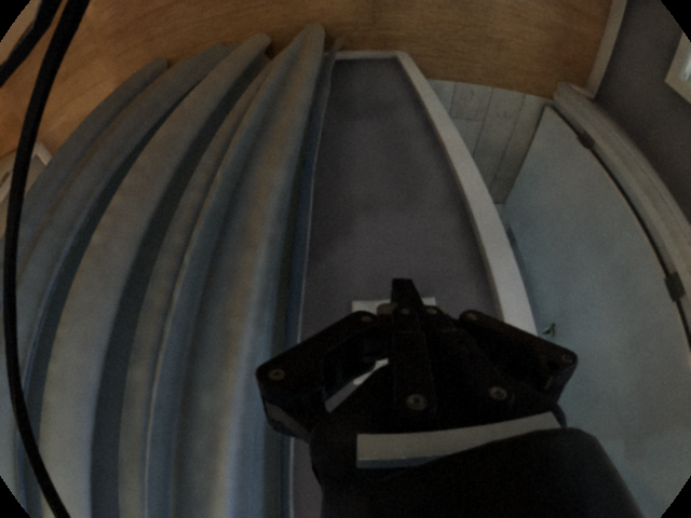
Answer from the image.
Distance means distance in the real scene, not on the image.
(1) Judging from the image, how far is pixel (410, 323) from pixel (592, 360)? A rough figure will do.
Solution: Around 1.33 m
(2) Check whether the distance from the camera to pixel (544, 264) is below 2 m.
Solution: Yep
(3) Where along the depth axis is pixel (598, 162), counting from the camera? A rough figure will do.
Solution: Around 0.80 m
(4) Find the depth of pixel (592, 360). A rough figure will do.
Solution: Around 0.83 m
